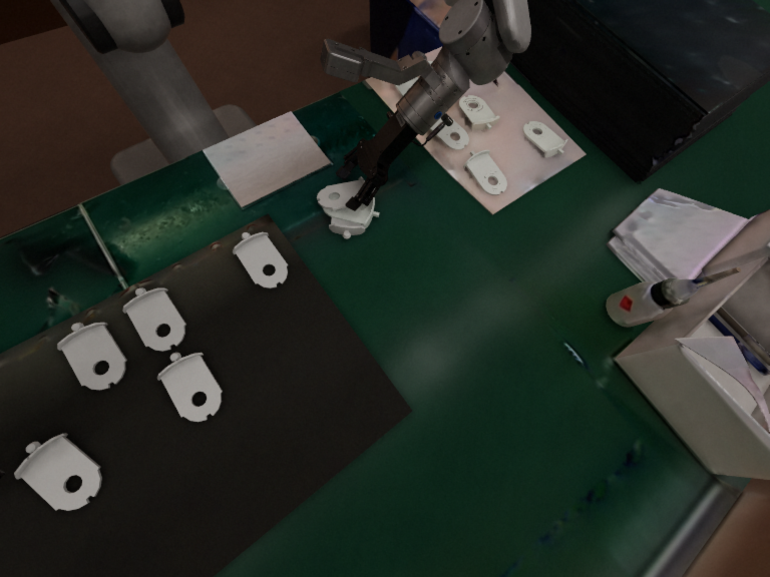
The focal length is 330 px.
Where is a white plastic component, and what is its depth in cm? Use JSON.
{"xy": [479, 119], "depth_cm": 65.5}
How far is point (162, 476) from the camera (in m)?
0.41
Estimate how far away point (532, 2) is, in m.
0.63
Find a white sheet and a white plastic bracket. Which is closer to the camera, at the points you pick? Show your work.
White sheet: pixel (279, 166), depth ≈ 58.1 cm
White plastic bracket: pixel (183, 369), depth ≈ 44.5 cm
Compare the depths: 44.5 < 58.1
Answer: white plastic bracket
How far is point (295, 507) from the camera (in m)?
0.42
